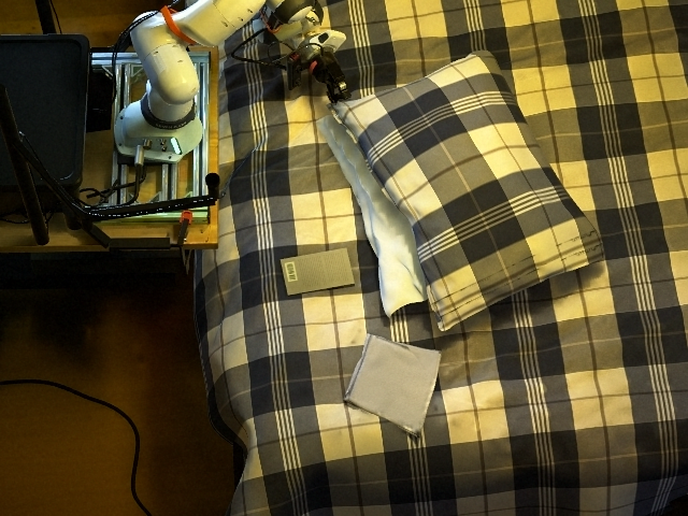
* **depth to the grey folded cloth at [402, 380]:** 4.3 m
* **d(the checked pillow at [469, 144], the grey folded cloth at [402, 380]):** 0.6 m
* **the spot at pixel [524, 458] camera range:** 4.3 m
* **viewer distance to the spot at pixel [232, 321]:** 4.5 m
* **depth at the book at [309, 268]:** 4.5 m
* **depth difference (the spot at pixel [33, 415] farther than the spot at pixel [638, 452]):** 0.7 m
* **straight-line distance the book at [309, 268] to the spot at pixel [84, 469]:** 1.0 m
